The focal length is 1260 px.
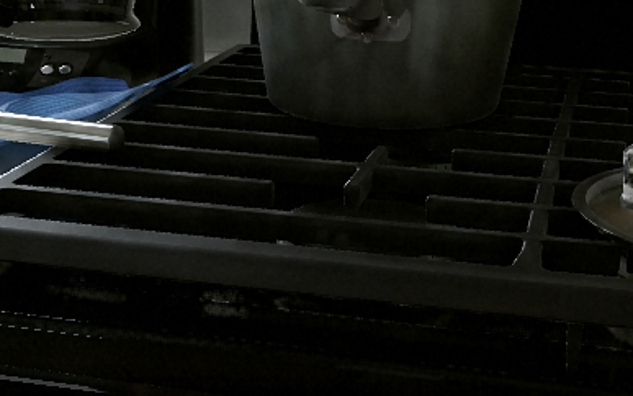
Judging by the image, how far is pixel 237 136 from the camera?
78.9 centimetres

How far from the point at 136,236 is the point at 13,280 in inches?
3.25

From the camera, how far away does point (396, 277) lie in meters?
0.56

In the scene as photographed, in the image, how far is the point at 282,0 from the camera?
79.6cm

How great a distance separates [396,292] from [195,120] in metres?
0.33

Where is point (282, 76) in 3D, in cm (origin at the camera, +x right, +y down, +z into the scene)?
(-2.2, -7.9, 82.3)

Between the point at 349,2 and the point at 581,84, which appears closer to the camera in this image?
the point at 349,2

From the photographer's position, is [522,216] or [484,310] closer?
[484,310]

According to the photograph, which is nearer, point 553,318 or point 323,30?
point 553,318

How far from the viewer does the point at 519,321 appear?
26.41 inches

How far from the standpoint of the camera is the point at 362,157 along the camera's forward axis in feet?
3.27

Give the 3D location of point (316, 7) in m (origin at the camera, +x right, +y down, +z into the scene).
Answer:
(0.000, -0.096, 0.635)

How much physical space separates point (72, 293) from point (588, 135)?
379mm

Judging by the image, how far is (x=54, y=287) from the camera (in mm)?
630

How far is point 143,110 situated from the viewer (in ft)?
2.79

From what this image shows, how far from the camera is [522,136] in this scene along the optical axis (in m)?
0.80

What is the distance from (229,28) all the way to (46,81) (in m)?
0.31
